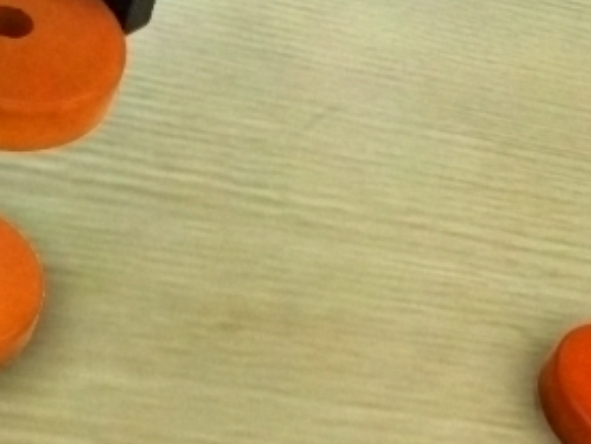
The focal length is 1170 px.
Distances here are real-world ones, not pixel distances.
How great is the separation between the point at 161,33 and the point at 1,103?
13.8 cm

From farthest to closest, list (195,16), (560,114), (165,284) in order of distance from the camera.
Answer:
1. (560,114)
2. (195,16)
3. (165,284)

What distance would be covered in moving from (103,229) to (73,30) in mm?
72

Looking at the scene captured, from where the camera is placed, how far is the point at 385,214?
0.28 meters

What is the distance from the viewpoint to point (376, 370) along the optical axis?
0.787 feet

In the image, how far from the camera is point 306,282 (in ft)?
0.82

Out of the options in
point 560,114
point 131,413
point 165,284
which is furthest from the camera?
point 560,114

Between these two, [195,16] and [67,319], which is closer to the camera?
[67,319]

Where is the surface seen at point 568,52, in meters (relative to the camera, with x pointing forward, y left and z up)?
(0.356, -0.080, 0.050)

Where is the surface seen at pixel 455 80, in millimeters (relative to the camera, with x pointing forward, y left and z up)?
(325, -43, 38)

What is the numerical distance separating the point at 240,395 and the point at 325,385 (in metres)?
0.02

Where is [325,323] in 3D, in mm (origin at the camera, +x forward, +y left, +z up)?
(244, -6, -21)

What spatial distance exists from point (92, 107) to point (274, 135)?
0.377ft

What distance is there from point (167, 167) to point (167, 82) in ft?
0.10

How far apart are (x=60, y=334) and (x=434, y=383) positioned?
0.253ft

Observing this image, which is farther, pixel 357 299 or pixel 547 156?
pixel 547 156

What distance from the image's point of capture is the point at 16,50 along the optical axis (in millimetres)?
166

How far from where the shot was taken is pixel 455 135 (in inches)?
12.07

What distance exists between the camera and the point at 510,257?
28.0 centimetres

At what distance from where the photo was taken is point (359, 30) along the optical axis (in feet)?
1.07

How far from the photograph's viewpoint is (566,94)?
1.113ft

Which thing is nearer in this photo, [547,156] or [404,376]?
[404,376]

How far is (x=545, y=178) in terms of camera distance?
12.10 inches
